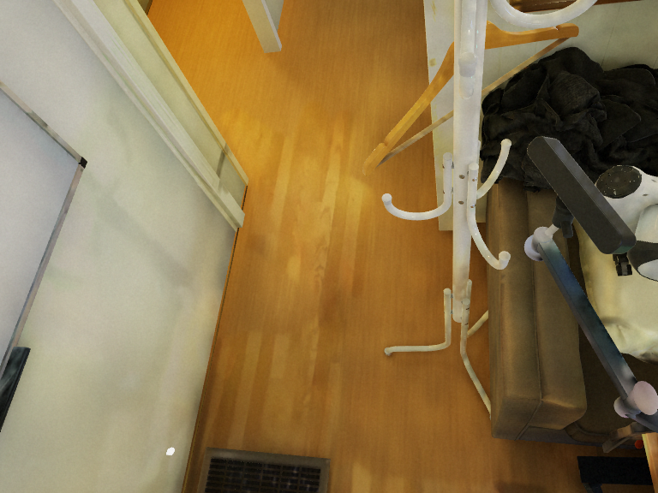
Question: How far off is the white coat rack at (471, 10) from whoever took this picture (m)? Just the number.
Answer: 0.57

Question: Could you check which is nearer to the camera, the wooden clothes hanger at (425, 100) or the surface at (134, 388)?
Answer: wooden clothes hanger at (425, 100)

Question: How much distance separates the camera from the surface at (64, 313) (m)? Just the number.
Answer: 1.27

